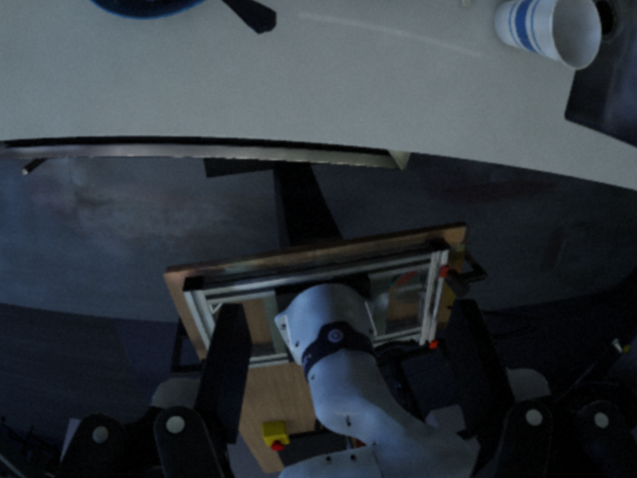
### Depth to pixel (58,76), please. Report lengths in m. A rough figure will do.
0.28 m

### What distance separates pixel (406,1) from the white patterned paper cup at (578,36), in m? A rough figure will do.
0.21 m

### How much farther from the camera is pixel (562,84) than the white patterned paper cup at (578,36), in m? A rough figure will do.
0.12 m

